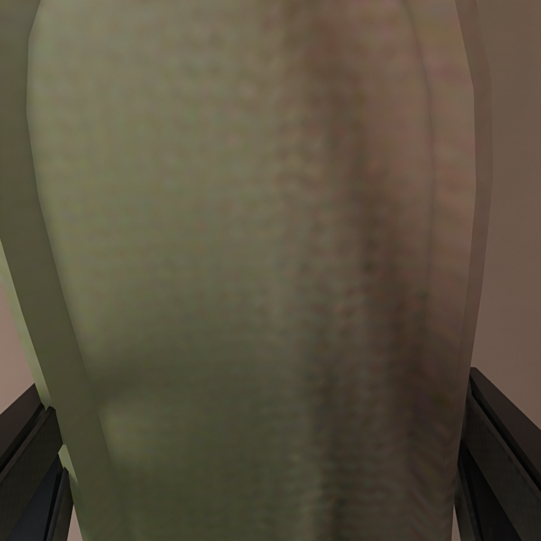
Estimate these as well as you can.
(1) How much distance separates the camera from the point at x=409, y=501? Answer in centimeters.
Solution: 11.7 cm, roughly.
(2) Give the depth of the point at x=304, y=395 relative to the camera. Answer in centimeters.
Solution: About 10.5 cm from the camera.
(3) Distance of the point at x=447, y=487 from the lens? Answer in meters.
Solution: Roughly 0.107 m.
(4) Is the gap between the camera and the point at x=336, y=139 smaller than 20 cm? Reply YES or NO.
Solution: YES
